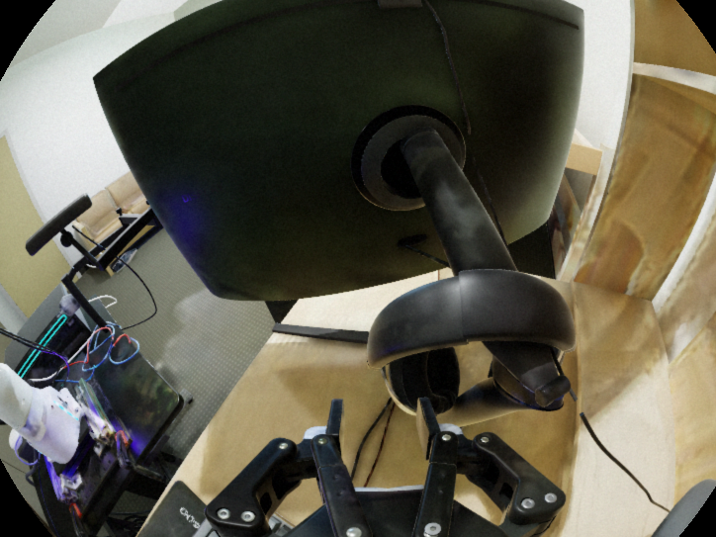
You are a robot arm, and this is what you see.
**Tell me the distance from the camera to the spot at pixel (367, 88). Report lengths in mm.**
221 mm

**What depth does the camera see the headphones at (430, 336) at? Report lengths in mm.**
160 mm

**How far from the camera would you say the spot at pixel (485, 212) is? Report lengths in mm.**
197 mm

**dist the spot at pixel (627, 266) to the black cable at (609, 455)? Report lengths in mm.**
508 mm

